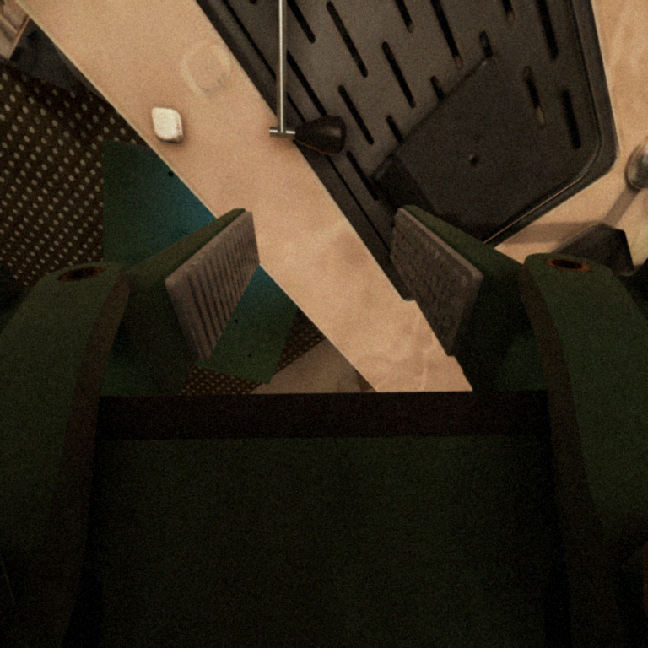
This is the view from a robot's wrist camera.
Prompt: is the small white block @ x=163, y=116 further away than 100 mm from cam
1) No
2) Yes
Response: 2

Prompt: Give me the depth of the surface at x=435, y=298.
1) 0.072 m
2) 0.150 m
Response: 1

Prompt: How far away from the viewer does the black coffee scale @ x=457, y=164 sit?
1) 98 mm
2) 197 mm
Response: 2

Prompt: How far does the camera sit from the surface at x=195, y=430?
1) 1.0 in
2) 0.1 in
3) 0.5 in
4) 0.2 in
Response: 1

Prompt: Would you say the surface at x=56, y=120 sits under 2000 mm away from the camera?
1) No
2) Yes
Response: 2

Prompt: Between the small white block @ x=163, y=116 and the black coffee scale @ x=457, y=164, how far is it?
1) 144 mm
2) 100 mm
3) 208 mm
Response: 3

